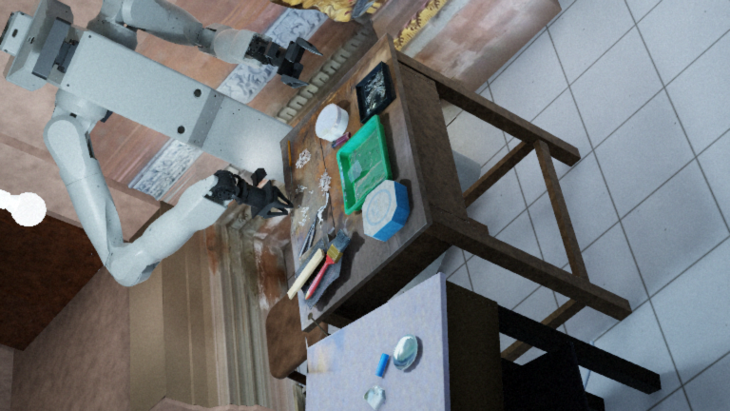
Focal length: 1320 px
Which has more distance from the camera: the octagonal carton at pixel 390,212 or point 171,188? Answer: point 171,188
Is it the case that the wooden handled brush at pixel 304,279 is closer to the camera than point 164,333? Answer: Yes.
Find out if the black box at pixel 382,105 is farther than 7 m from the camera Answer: No.
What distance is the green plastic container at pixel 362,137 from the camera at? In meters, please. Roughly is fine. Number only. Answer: 3.6
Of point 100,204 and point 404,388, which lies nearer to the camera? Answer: point 404,388
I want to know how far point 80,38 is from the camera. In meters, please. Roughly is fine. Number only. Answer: 3.7
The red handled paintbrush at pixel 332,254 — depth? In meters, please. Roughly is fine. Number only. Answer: 3.5
